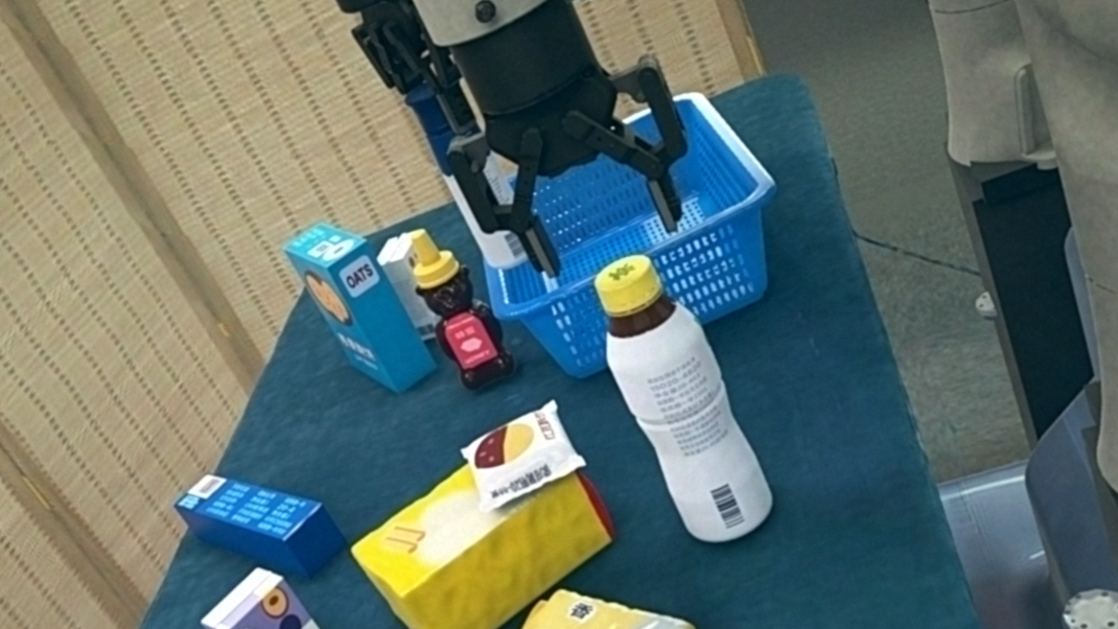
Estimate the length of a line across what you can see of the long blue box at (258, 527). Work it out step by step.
Physical size ≈ 7.0 cm
Edge pixels: (248, 556), (272, 490)
Size in the image = √((272 - 248)² + (556 - 490)²) = 70 px
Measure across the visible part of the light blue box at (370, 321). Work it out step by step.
Physical size ≈ 20.4 cm
Edge pixels: (314, 227), (410, 387)
Size in the image = √((410 - 314)² + (387 - 227)²) = 187 px
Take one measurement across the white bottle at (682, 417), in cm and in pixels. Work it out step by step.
Physical size ≈ 6.0 cm
Edge pixels: (645, 433), (728, 399)
Size in the image = √((728 - 645)² + (433 - 399)²) = 90 px
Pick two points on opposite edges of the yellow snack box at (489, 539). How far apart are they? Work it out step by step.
Physical size ≈ 17.6 cm
Edge pixels: (394, 611), (579, 472)
Size in the image = √((579 - 394)² + (611 - 472)²) = 231 px
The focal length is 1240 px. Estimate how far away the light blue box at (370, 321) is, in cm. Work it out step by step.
Depth = focal length × physical size / size in the image = 1240 × 20.4 / 187 = 135.3 cm
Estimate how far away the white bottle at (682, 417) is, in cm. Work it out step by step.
Depth = focal length × physical size / size in the image = 1240 × 6.0 / 90 = 82.7 cm
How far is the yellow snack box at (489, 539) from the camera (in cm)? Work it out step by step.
Depth = focal length × physical size / size in the image = 1240 × 17.6 / 231 = 94.5 cm
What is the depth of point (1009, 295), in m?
1.16
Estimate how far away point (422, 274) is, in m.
1.18
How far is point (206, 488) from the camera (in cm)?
123.6
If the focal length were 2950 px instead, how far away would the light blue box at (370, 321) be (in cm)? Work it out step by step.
Depth = focal length × physical size / size in the image = 2950 × 20.4 / 187 = 321.8 cm
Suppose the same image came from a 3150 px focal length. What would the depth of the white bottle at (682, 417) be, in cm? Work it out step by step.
Depth = focal length × physical size / size in the image = 3150 × 6.0 / 90 = 210.0 cm
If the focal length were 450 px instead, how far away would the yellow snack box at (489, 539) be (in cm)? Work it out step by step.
Depth = focal length × physical size / size in the image = 450 × 17.6 / 231 = 34.3 cm
